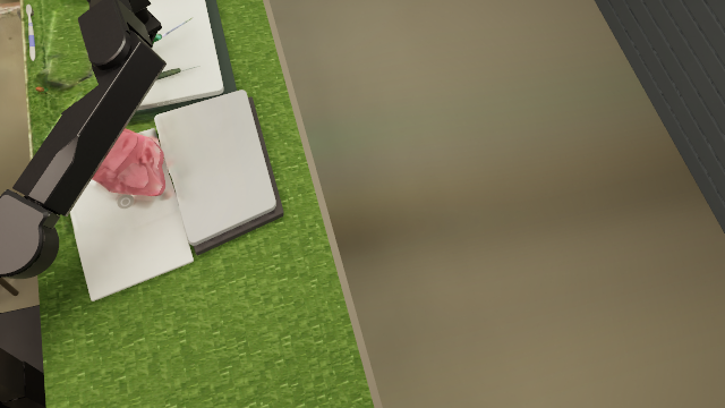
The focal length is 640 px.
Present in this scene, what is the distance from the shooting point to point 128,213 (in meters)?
1.383

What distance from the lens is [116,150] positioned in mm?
1394

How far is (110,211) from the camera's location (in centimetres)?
138.1

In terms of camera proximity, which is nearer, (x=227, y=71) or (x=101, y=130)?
(x=101, y=130)

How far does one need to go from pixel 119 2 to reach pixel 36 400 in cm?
89.0

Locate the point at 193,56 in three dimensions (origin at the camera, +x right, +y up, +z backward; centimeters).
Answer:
(-41.3, 36.0, -155.4)

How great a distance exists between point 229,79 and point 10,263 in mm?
713

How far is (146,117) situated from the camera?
1.496 m

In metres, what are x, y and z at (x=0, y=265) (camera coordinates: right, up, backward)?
(-0.575, -0.098, -1.013)

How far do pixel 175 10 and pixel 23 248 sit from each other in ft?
2.673

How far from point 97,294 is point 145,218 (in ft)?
0.615

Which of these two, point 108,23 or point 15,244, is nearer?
point 15,244

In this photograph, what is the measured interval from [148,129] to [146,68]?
375 mm

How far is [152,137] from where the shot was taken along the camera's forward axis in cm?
147.4

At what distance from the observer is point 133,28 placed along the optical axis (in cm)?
116.0

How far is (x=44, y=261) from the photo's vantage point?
3.538 feet

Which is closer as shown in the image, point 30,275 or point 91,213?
point 30,275

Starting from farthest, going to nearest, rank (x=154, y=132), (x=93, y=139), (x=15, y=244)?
1. (x=154, y=132)
2. (x=93, y=139)
3. (x=15, y=244)

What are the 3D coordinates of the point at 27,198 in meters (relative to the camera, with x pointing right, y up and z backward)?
(-0.558, 0.009, -1.063)

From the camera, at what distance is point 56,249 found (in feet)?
3.657

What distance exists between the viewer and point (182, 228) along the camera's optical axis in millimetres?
1382

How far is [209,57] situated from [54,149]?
1.878 ft

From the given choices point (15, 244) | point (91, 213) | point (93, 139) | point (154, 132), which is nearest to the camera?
point (15, 244)
